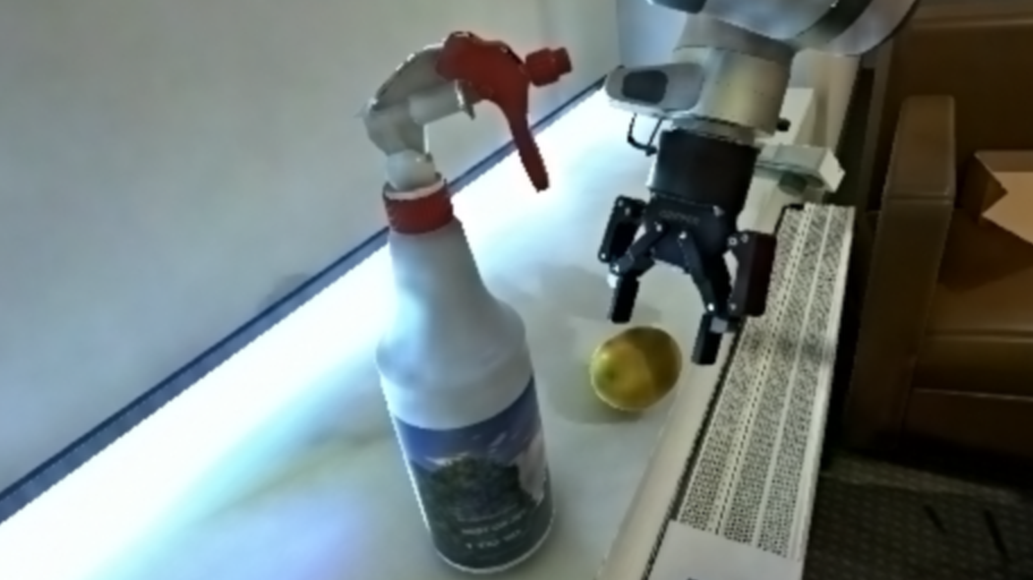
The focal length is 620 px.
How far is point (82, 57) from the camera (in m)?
0.432
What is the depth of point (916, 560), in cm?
117.4
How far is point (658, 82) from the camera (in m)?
0.432
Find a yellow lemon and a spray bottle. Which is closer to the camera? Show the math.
Yellow lemon: at (642, 377), depth ≈ 46.6 cm
Spray bottle: at (458, 476), depth ≈ 34.3 cm
Comparison: 34.3 < 46.6
Answer: spray bottle
